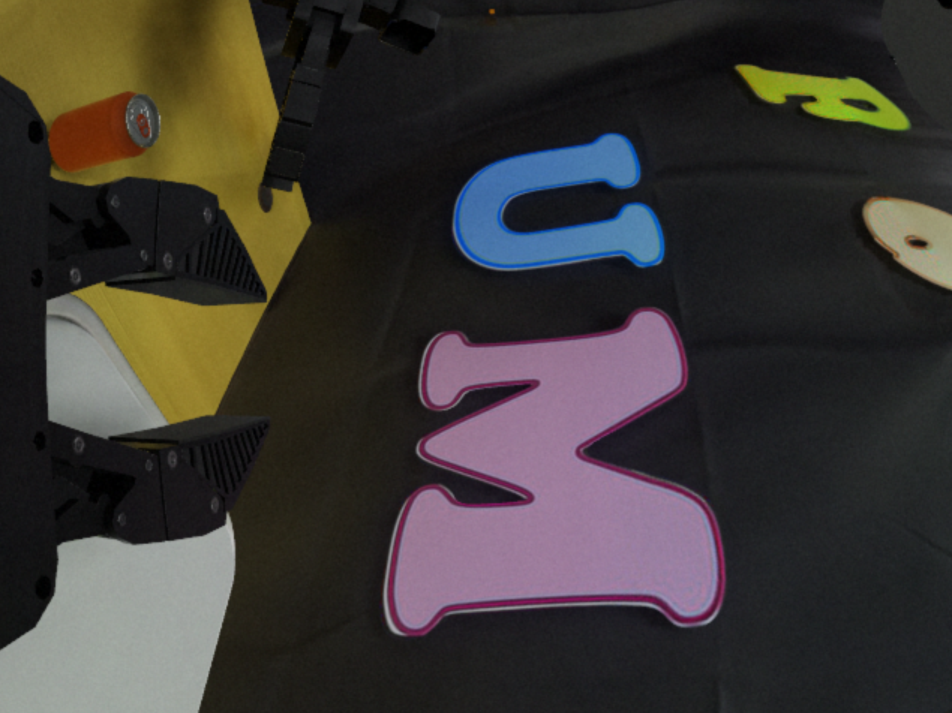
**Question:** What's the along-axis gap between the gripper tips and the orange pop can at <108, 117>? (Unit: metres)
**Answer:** About 0.212 m.

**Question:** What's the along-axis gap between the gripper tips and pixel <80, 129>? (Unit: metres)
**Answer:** About 0.217 m.

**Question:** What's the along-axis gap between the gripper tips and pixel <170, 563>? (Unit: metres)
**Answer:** About 0.034 m.

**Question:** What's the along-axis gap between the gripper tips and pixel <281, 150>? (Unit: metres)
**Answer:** About 0.199 m.

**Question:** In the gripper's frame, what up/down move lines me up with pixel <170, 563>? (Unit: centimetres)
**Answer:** 10.0 cm down.

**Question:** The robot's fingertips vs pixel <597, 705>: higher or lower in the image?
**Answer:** Higher.

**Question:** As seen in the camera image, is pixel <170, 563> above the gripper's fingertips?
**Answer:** No.

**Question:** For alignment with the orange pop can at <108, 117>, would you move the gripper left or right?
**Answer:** Left.

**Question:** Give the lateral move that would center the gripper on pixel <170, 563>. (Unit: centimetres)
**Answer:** 5.7 cm to the left.

